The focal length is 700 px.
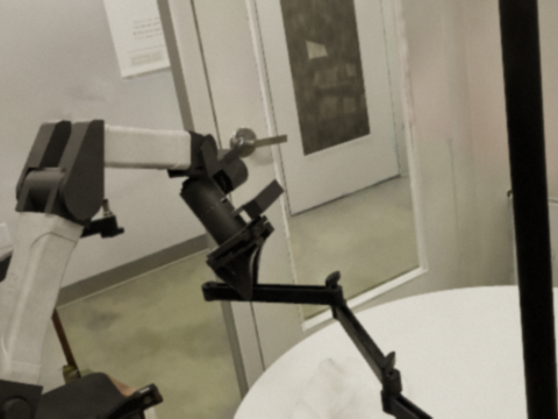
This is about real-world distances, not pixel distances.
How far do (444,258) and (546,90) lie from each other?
708mm

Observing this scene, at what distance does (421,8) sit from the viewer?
229.4 centimetres

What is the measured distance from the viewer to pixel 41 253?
2.711 ft

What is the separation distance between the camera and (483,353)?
1.279 metres

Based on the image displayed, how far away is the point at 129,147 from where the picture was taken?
0.940 m

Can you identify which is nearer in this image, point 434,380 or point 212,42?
point 434,380

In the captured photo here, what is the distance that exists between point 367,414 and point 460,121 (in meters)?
1.671

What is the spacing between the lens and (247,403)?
1.258 meters

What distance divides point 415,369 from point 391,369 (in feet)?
1.380

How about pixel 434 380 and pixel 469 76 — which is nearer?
pixel 434 380

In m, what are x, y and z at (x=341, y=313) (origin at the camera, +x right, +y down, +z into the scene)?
(0.093, 0.156, 1.053)

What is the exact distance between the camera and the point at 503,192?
8.219 ft

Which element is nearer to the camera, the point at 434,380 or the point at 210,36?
the point at 434,380

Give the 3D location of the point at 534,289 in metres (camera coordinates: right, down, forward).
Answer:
(0.211, 0.066, 0.579)

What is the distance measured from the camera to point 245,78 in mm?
1990

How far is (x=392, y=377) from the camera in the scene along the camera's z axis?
0.873 m

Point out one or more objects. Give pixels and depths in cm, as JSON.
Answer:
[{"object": "black vertical post", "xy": [521, 89], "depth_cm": 52.5}]

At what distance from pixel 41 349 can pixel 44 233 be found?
137 millimetres
